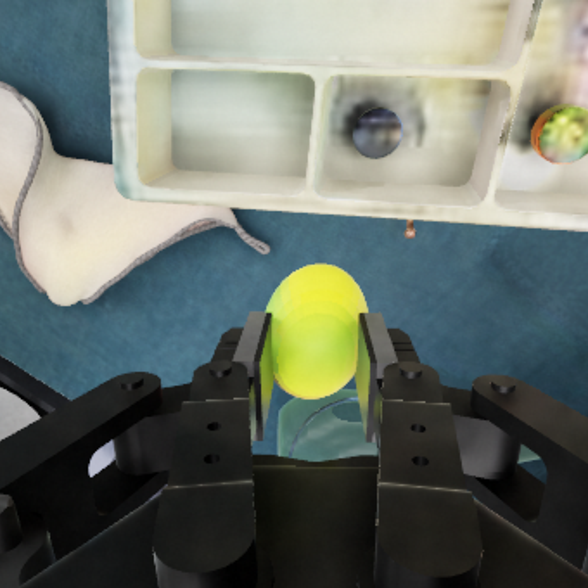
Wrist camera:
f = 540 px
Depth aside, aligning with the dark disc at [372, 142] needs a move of 0.019 m right and 0.054 m up.
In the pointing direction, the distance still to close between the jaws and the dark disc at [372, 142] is 0.058 m.
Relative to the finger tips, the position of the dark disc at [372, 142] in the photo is higher.
